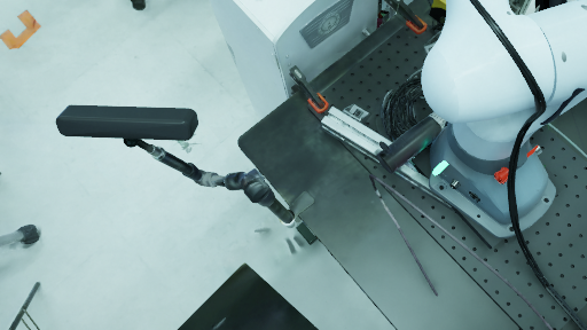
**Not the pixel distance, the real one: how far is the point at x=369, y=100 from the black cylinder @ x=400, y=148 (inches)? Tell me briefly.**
Estimated: 6.3 inches.

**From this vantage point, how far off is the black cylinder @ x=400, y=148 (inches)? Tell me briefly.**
36.2 inches, roughly.

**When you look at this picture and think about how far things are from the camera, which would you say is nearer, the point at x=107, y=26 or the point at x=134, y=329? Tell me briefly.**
That would be the point at x=134, y=329.

